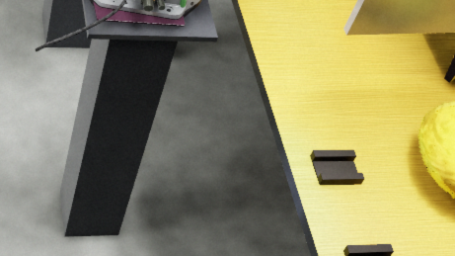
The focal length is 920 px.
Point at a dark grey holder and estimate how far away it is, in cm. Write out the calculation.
Location: (346, 174)
Edge pixels: (313, 168), (356, 166)
Apparent size = √((356 - 313)² + (168 - 166)²) = 43 px
Real size ≈ 7.4 cm
Depth = focal length · real size / apparent size = 920 · 7.4 / 43 = 158.3 cm
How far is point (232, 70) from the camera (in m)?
2.666
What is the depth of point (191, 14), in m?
1.691
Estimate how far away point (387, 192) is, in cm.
150.2
